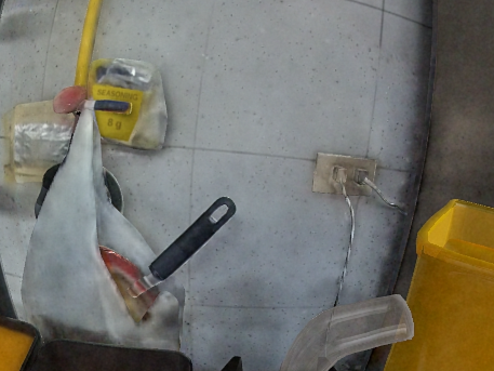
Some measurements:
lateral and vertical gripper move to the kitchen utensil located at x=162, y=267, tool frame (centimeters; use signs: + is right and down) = [-16.1, +9.0]
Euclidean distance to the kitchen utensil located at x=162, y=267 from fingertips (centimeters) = 30.9
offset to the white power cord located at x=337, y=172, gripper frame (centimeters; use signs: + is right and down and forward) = [+9.2, -1.5, +39.2]
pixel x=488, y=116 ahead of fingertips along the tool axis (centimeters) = 22.8
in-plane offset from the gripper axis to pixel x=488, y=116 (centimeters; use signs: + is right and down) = [+25.9, -11.7]
